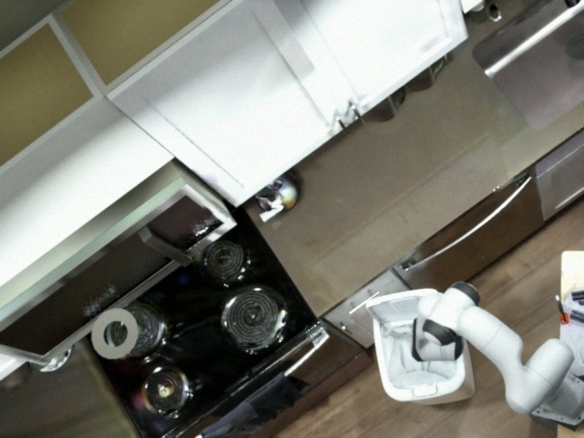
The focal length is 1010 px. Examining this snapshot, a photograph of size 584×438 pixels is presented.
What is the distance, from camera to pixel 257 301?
365.1 cm

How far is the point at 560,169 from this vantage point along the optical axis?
3.764m

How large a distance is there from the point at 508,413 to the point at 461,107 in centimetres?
135.3

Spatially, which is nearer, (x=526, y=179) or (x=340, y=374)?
(x=526, y=179)

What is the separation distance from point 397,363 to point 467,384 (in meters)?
0.294

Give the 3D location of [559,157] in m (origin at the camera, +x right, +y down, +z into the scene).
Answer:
(0.960, -0.222, 3.619)

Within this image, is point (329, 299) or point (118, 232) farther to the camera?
point (329, 299)

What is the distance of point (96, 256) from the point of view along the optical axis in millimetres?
2835

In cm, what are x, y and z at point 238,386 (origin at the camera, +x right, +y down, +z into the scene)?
(-19.1, 59.3, 357.0)

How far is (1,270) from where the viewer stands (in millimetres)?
2792

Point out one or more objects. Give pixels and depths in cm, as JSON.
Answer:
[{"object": "cabinet door", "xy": [213, 120], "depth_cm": 274.9}, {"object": "dark towel", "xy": [244, 416], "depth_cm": 364.8}, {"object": "white bin", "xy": [404, 308], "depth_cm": 373.6}]

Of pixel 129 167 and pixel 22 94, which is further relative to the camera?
pixel 129 167

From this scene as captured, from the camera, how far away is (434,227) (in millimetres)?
3506

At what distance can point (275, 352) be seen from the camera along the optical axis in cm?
354.2

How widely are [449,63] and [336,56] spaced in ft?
3.066

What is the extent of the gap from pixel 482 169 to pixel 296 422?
152.1 centimetres

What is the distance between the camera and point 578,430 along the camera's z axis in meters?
3.344

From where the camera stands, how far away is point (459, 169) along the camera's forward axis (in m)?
3.536
